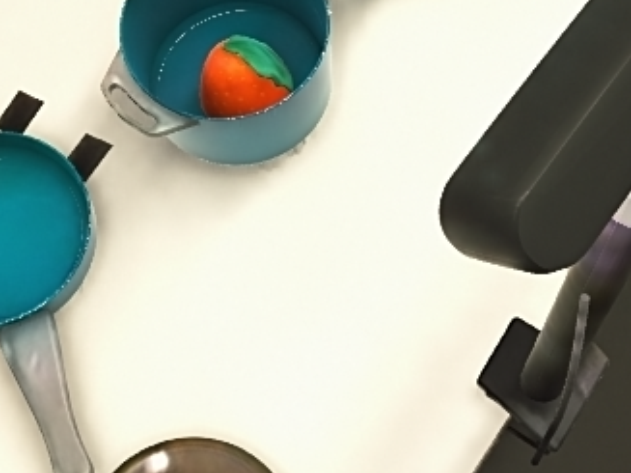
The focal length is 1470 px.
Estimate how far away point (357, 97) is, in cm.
84.8
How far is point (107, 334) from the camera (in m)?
0.80
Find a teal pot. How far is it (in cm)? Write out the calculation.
Location: (174, 27)
Edges: (123, 4), (331, 63)
Apparent size = √((331 - 123)² + (63 - 4)²) = 216 px
Physical size ≈ 11.8 cm
Distance = focal length × physical size / apparent size = 1470 × 11.8 / 216 = 80.3 cm
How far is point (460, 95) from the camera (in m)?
0.84
